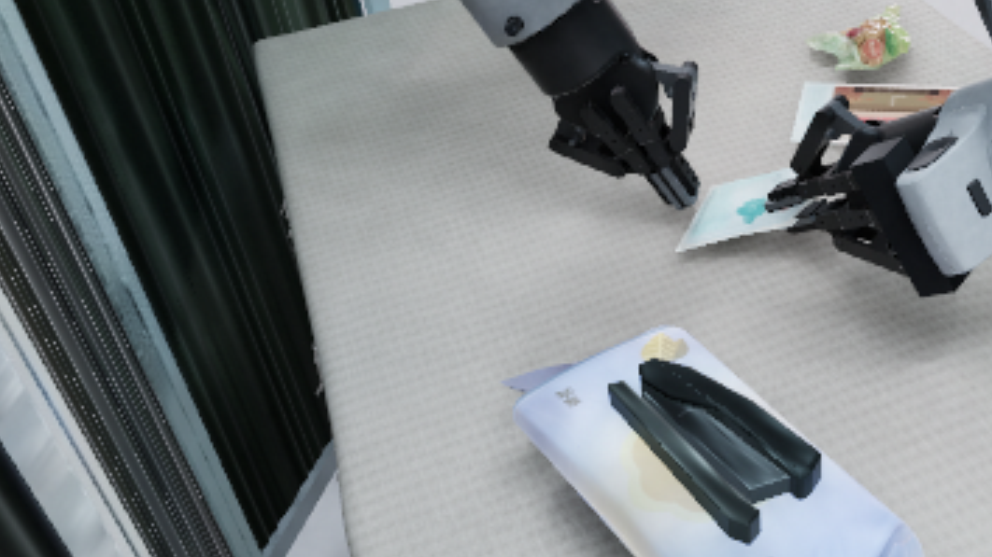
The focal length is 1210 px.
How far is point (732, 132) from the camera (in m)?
0.990
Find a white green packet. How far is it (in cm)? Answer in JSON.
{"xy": [729, 202], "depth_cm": 87.3}
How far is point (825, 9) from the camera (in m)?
1.142
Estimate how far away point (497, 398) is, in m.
0.772
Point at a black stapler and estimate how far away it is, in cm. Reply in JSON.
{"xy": [701, 426], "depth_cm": 61.3}
